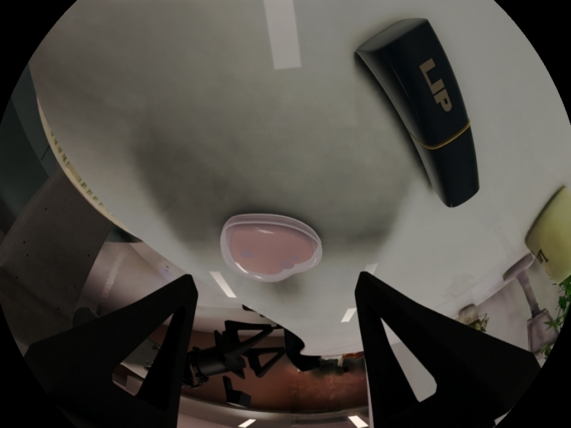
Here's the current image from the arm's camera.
Prompt: Work out whether the dark lipstick tube seen at 442,117 or the small potted plant seen at 469,314 is the more distant one.
Response: small potted plant

Prompt: Work out whether the pink heart-shaped container seen at 247,250 or the spot at pixel 413,30 is the more distant one.
Response: pink heart-shaped container seen at 247,250

Prompt: Work out whether the spot at pixel 117,339 or the spot at pixel 62,170 is the more distant one.
Response: spot at pixel 62,170

Prompt: Work out whether the spot at pixel 435,90 or the spot at pixel 79,210 is the more distant one.
Response: spot at pixel 79,210

Prompt: Work out whether the spot at pixel 392,324 or the spot at pixel 358,316 is the more distant one.
Response: spot at pixel 358,316

